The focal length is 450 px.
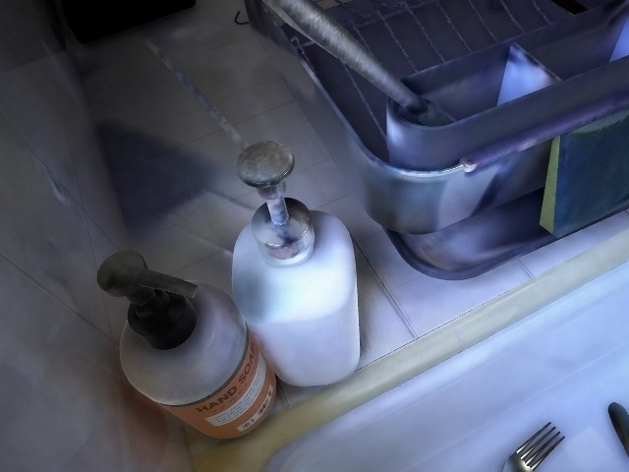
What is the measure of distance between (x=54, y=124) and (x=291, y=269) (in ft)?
0.820

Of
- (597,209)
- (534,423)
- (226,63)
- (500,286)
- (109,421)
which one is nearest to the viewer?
(109,421)

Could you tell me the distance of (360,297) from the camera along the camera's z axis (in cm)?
36.5

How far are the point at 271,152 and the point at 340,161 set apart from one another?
7.05 inches

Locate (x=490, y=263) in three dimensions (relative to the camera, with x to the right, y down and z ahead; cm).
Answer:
(12.4, 1.9, 31.5)

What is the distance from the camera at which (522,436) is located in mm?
443

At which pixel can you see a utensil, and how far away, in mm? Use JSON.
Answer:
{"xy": [317, 16], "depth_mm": 183}

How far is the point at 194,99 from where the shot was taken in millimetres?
530

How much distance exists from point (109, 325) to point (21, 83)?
0.609 ft

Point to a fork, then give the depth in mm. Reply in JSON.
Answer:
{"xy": [521, 465], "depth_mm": 430}

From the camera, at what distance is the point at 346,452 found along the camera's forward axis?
348 mm

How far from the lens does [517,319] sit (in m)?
0.359

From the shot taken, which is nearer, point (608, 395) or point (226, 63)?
point (608, 395)

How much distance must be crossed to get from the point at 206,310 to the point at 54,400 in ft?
0.253

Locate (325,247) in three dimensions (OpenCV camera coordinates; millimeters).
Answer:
(6, 6, 234)

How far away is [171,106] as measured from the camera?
52.7 cm

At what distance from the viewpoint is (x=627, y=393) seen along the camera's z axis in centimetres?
45.9

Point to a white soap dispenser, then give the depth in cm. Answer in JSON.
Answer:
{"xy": [306, 330], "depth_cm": 23.9}

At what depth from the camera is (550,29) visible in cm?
28.7

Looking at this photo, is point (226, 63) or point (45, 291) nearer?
point (45, 291)
